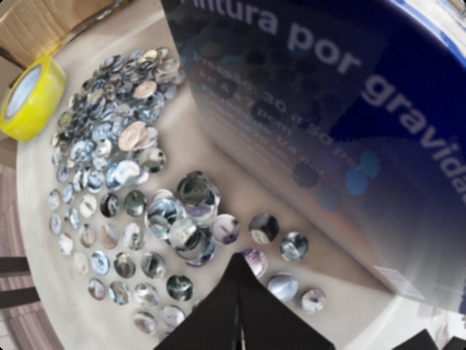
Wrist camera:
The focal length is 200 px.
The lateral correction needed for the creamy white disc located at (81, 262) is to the left.
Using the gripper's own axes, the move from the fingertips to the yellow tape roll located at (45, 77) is 22.3 cm left, 14.0 cm up and 9.3 cm forward.
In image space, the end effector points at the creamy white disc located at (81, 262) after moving down.
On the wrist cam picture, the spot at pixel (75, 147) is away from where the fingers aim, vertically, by 5.6 cm up.
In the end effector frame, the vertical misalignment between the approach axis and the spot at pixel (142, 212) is 0.8 cm up.
